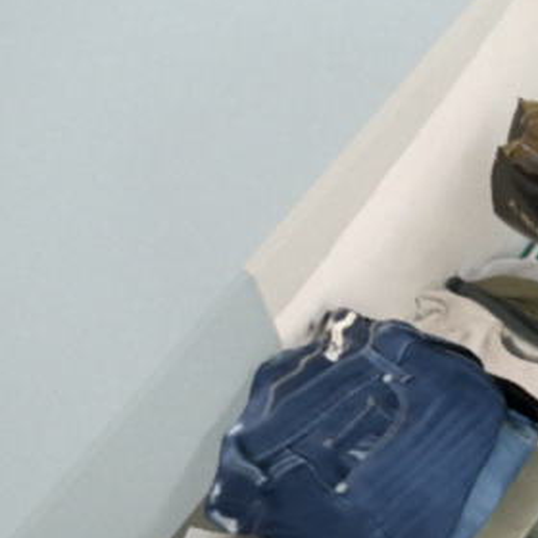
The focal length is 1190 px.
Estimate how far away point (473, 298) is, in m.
1.694
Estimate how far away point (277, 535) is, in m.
1.252
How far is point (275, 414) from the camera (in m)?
1.305
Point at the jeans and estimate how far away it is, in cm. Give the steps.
Pixel: (362, 440)
Edges: (253, 393), (463, 510)
Span in the image = √((463 − 253)² + (510 − 393)²) = 240 px
Actual span ≈ 25.8 cm
Depth = focal length × actual span ÷ span in the image = 1190 × 25.8 ÷ 240 = 127.9 cm
